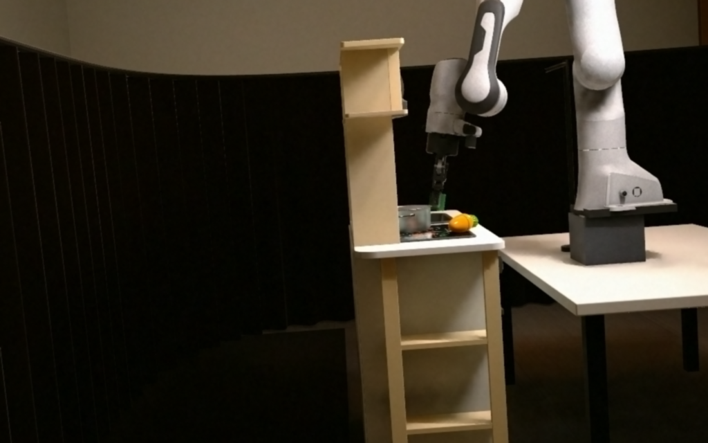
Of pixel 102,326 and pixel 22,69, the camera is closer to pixel 22,69.
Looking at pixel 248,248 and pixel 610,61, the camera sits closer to pixel 610,61.
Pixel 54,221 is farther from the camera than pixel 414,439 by 1 foot.
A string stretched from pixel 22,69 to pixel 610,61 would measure 4 feet.
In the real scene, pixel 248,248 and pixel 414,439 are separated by 6 feet, point to point.
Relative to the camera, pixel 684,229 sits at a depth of 9 feet.
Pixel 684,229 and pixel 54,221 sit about 6 feet from each other.
